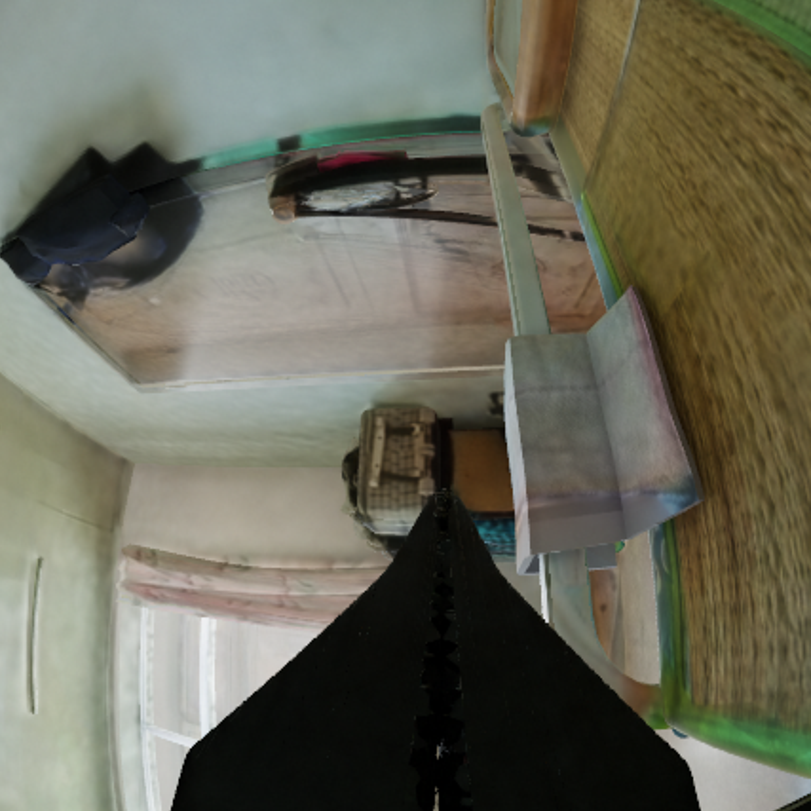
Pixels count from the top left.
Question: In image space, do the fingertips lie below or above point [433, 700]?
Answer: above

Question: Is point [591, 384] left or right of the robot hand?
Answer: right

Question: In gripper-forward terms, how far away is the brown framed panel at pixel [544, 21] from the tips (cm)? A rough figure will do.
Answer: about 36 cm

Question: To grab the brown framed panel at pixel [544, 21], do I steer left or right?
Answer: right

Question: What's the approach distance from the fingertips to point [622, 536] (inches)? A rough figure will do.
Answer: about 4 in

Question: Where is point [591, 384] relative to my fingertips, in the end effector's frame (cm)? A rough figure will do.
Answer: 10 cm right, 7 cm down, 19 cm forward

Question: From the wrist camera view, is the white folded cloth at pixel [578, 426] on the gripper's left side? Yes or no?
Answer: no

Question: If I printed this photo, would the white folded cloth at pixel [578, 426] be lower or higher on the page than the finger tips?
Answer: higher

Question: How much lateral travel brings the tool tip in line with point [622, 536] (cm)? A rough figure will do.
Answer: 10 cm right

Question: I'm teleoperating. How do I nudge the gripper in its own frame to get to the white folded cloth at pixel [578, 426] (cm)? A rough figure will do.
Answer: 8 cm right, 9 cm down, 17 cm forward

